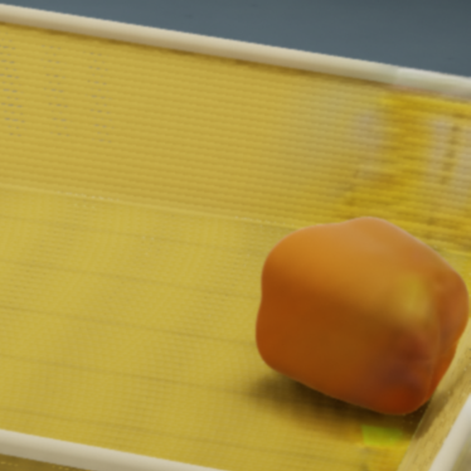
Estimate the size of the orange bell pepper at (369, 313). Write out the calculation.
True size ≈ 7.7 cm
Endpoints: (263, 264), (455, 353)
Size in the image = √((455 − 263)² + (353 − 264)²) = 212 px
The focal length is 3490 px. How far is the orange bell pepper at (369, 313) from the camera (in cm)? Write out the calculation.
Distance = focal length × true size / size in the image = 3490 × 7.7 / 212 = 126.8 cm
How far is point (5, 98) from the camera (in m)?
1.501
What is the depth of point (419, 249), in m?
1.275
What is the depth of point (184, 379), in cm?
130.7
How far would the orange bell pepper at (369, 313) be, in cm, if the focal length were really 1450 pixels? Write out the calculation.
Distance = focal length × true size / size in the image = 1450 × 7.7 / 212 = 52.7 cm
